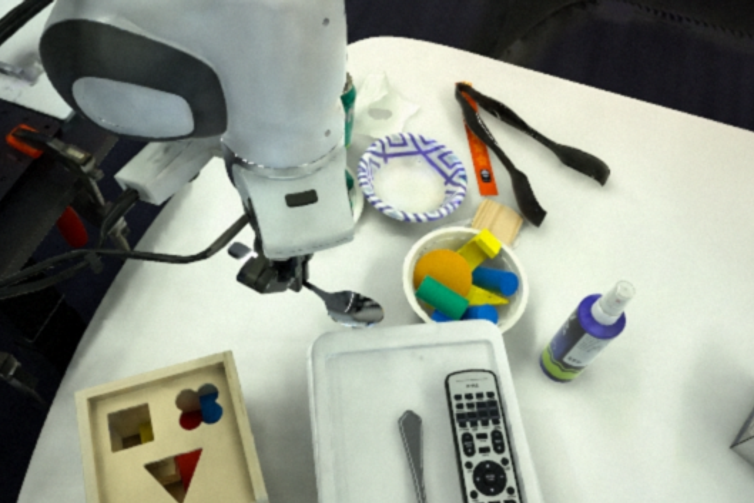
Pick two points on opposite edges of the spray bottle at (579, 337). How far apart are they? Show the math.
Actual size ≈ 5.1 cm
Opposite edges: (564, 322), (597, 356)
Apparent size = √((597 - 564)² + (356 - 322)²) = 47 px
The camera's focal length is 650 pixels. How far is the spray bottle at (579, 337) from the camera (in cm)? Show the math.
Depth = focal length · actual size / apparent size = 650 · 5.1 / 47 = 70.5 cm
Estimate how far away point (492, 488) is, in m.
0.561
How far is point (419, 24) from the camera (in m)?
2.230
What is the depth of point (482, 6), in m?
2.321
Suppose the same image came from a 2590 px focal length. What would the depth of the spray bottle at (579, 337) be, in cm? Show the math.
Depth = focal length · actual size / apparent size = 2590 · 5.1 / 47 = 281.0 cm
